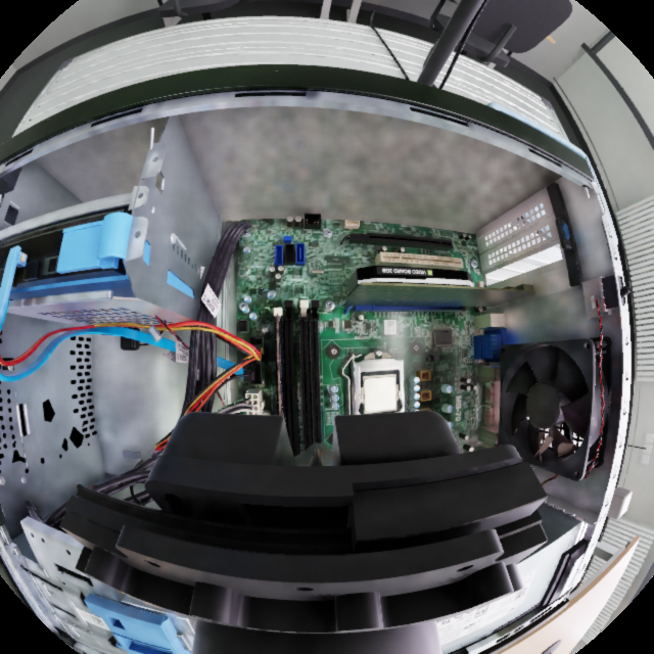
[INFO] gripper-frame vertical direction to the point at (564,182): Up.
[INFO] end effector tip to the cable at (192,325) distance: 112 millimeters.
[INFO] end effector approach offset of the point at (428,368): 98 millimeters.
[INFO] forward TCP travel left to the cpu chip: 80 millimeters.
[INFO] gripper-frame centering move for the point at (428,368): Right by 100 millimeters / down by 16 millimeters.
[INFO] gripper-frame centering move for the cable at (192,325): Left by 83 millimeters / up by 51 millimeters.
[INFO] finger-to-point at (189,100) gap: 185 millimeters.
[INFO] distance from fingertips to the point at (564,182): 259 millimeters.
